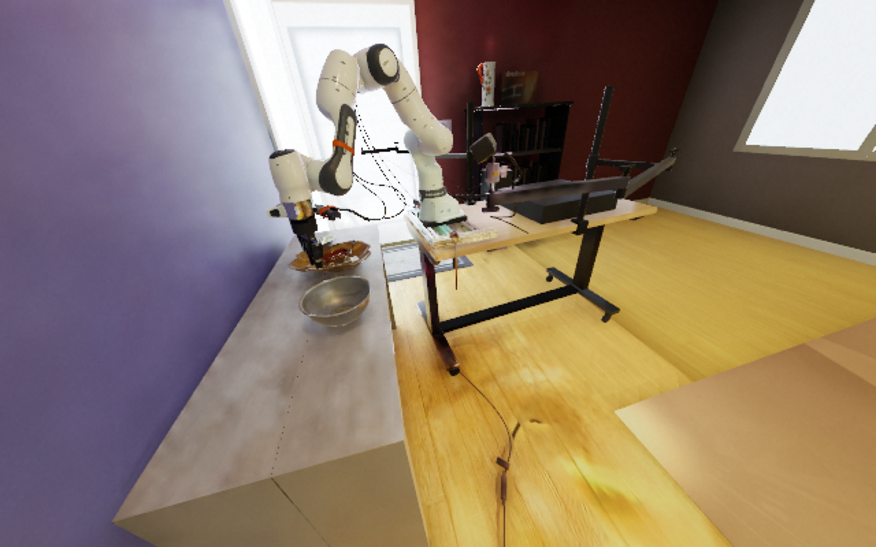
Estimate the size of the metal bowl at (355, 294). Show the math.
True span ≈ 19.4 cm
Opposite edges: (300, 301), (369, 301)
Span in the image = 369 - 300 = 69 px
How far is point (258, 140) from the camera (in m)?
1.251
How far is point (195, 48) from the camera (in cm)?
86.0
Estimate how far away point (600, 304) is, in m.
1.732
